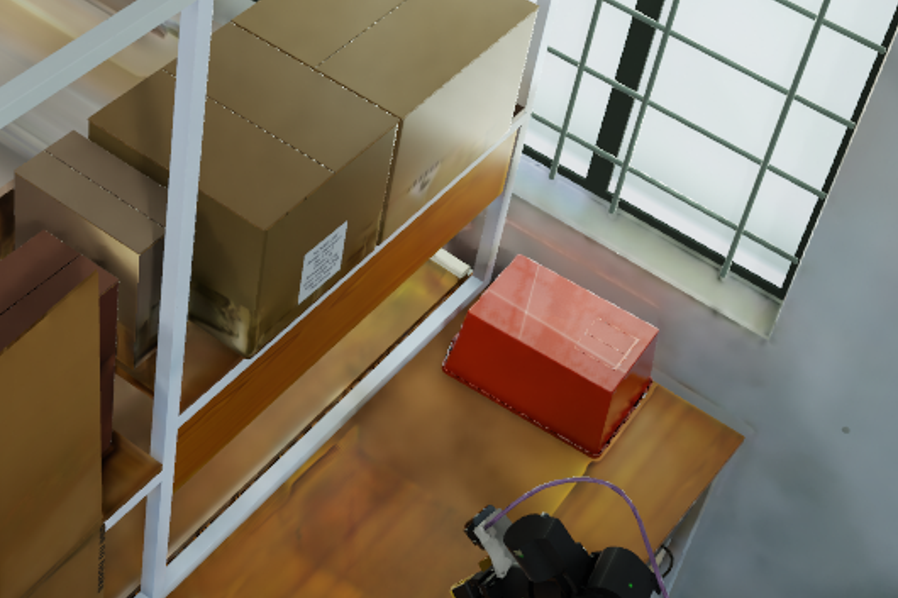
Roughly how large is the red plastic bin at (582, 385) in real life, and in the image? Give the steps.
Real size ≈ 35.0 cm
Edges: (472, 305), (640, 402)
Size in pixels = √((640 - 472)² + (402 - 305)²) = 194 px
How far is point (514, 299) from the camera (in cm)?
303.7
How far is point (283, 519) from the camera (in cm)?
281.9
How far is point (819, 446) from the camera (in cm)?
309.4
